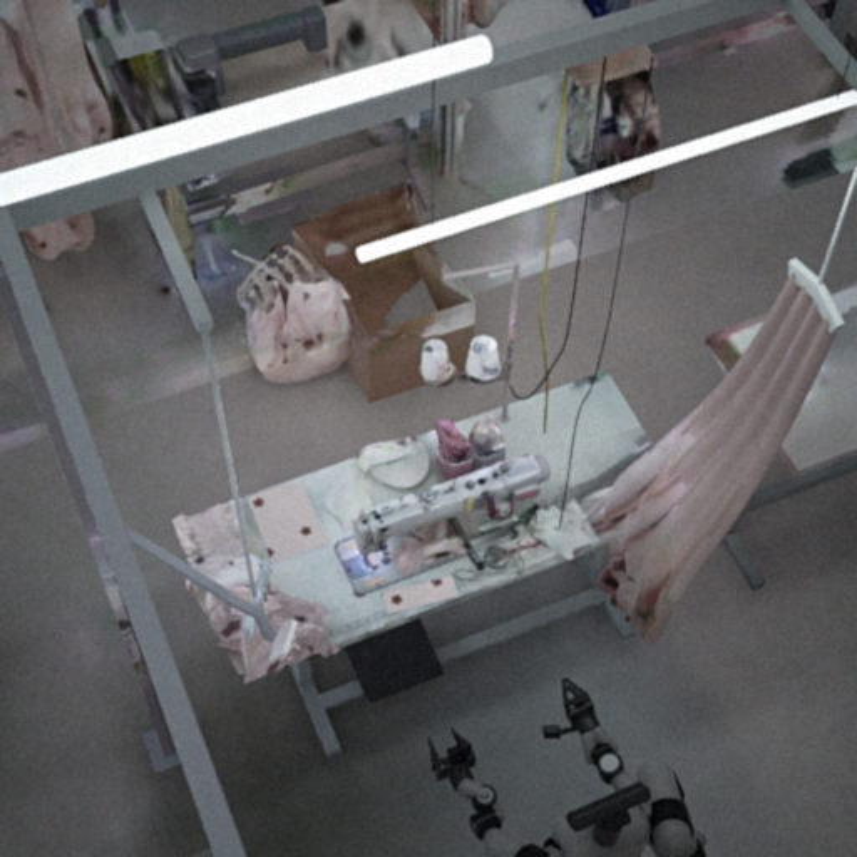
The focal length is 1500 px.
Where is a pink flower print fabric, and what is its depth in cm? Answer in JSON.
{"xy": [297, 523], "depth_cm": 420.4}
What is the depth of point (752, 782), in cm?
460.0
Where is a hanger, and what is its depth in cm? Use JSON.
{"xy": [826, 303], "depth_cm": 345.6}
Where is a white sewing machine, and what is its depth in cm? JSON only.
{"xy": [461, 496], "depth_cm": 400.8}
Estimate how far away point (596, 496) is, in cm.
426.4
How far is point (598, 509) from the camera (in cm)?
423.8
